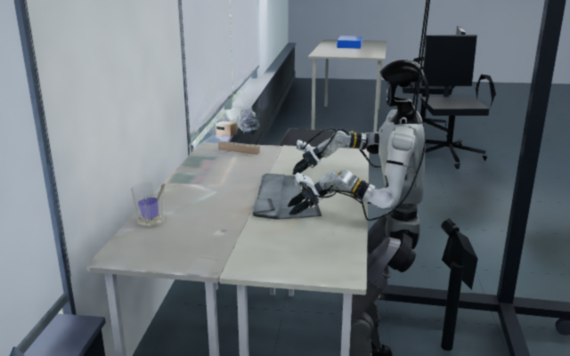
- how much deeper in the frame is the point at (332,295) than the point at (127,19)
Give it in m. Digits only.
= 0.63
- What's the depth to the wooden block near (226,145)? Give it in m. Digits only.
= 2.51
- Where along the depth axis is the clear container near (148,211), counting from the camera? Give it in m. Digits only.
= 1.77
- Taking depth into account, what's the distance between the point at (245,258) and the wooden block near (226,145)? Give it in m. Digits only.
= 0.99
